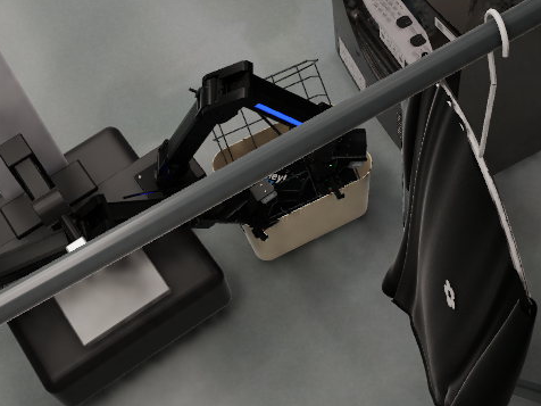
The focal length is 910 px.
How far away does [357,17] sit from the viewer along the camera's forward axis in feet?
7.910

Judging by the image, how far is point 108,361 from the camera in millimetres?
2115

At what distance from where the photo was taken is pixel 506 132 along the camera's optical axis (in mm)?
2279

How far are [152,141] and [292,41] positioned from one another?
0.523 meters

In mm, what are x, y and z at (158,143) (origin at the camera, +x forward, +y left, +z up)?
(2643, 325, 171)

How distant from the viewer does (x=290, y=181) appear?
2.426 meters

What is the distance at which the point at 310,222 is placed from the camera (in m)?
2.328

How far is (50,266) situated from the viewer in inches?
33.41

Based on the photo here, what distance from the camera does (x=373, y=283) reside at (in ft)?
7.751

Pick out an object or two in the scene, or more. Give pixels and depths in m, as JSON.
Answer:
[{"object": "coat hanger", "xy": [475, 147], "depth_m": 1.123}]

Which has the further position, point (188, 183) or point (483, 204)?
point (188, 183)

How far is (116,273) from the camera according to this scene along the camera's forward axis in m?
2.157

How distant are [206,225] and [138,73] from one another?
35.10 inches

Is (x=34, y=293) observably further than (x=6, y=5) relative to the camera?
No

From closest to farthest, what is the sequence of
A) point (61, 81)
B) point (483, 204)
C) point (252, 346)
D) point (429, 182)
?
point (483, 204), point (429, 182), point (252, 346), point (61, 81)

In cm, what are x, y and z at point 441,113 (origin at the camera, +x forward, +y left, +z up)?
(121.4, -22.6, 11.8)

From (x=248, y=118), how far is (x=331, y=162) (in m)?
0.705

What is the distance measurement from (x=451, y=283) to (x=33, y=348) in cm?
118.5
